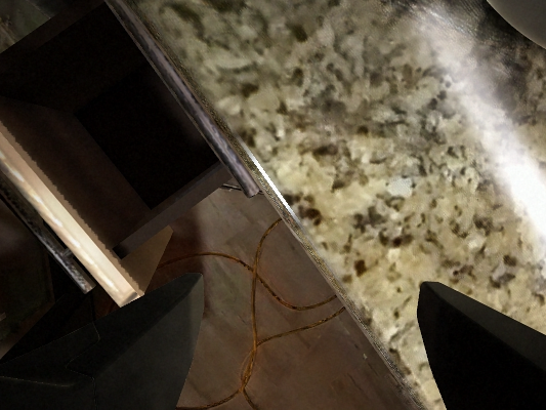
shallower of the surface at (239, 49) and the surface at (108, 132):
the surface at (239, 49)
shallower of the surface at (455, 293) and the surface at (296, 178):
the surface at (455, 293)
spatial distance the surface at (386, 232) to the surface at (108, 132):
46.8 centimetres
the surface at (386, 232) depth:
21.5 centimetres
